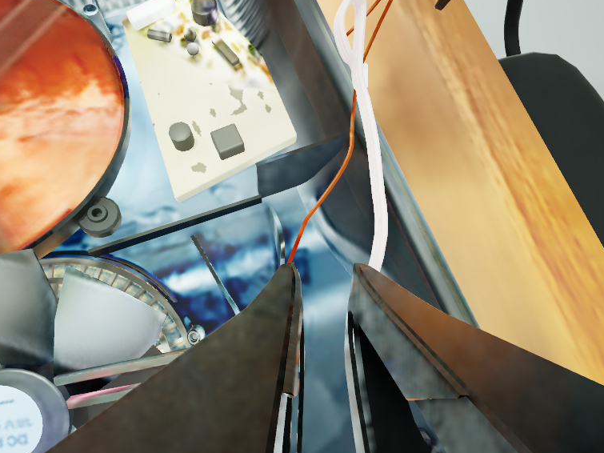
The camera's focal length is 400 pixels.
Q: Please tell me the depth of the cream circuit board near x=230, y=94 as seen from the camera.
A: 19.8 cm.
Q: How far off is the surface at x=52, y=171 from whoever took this picture?
A: 15.8 cm.
Q: Distance of the surface at x=385, y=430 from the lens?
A: 7.8 cm.
Q: If I'm looking through this camera, how far away is the surface at x=30, y=415?
A: 12.2 cm.
Q: Please report the distance between the lens and the surface at x=71, y=262.
A: 17.5 cm.
